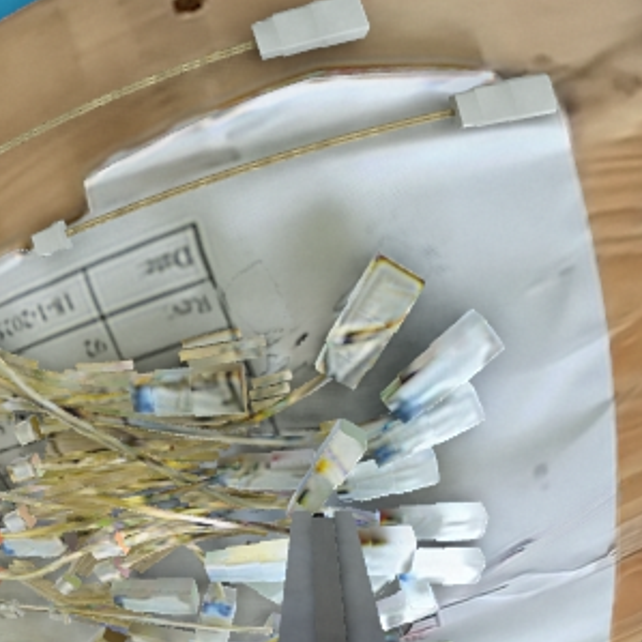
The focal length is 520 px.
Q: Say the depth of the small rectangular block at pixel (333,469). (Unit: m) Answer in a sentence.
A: The small rectangular block at pixel (333,469) is at a depth of 0.131 m.
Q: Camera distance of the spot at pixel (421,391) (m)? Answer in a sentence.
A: From the lens, the spot at pixel (421,391) is about 0.138 m away.
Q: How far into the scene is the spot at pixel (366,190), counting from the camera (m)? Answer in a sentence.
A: In camera coordinates, the spot at pixel (366,190) has a depth of 0.135 m.
